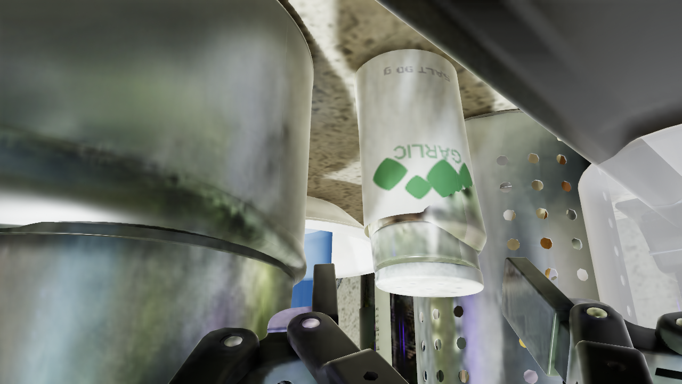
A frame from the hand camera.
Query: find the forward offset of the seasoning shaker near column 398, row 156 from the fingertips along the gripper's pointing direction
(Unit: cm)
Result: 2.4cm.
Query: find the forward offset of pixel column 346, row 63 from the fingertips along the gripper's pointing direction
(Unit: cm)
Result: 7.2cm.
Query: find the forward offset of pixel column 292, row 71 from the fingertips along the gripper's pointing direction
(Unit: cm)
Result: 3.3cm.
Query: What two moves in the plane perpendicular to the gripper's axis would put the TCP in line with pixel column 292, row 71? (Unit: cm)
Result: Left 4.5cm and up 7.2cm.
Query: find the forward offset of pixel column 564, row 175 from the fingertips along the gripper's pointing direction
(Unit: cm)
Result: 7.8cm.
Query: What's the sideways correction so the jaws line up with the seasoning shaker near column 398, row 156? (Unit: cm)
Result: Left 0.4cm.
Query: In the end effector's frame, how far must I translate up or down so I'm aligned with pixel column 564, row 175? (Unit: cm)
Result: Up 2.0cm.
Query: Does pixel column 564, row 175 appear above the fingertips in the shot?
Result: Yes.
